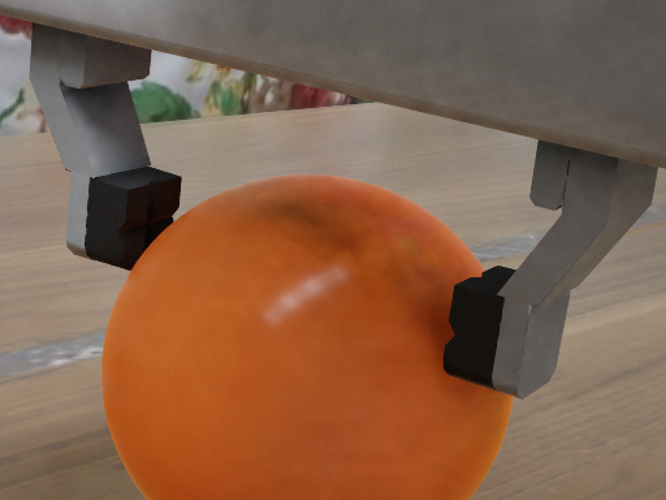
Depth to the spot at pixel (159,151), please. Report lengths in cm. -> 80.7 cm.
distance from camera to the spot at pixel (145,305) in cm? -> 27.6 cm.
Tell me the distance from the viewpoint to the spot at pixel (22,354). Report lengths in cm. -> 51.1 cm.
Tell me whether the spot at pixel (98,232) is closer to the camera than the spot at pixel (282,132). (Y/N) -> Y.
